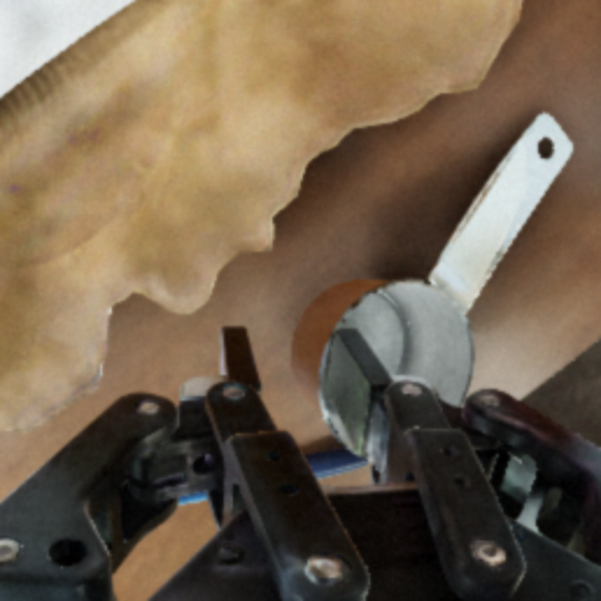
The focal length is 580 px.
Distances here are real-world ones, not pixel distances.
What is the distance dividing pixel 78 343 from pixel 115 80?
7.4 cm

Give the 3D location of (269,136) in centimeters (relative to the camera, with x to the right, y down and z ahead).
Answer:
(-0.6, -3.8, 13.0)

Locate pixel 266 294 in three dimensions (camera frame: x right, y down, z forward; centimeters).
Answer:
(-1.1, -0.2, 19.3)

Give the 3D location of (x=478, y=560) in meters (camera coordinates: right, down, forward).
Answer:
(0.027, 0.037, 0.077)

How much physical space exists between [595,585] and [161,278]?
11.5 cm

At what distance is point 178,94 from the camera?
140mm

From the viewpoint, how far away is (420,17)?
0.122 m

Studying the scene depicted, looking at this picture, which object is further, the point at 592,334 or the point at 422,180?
the point at 592,334

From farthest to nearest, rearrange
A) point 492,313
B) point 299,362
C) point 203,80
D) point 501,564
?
1. point 492,313
2. point 299,362
3. point 203,80
4. point 501,564

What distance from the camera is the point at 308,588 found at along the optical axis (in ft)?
0.225

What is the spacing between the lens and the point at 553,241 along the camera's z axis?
7.47 inches

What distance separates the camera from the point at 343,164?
6.90 inches

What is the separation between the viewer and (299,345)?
174 millimetres

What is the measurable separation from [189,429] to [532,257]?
134 millimetres

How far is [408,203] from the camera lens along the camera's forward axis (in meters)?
0.182

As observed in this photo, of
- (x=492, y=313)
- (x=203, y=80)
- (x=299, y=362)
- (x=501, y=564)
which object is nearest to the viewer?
(x=501, y=564)

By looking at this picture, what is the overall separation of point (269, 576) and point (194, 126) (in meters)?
0.105

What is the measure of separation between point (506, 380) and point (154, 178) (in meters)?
0.149

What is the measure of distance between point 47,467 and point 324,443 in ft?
0.472

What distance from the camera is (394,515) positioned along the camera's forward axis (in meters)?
0.094

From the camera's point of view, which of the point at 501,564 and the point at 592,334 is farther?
the point at 592,334

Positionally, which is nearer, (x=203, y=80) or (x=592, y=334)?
(x=203, y=80)

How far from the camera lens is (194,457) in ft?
0.386
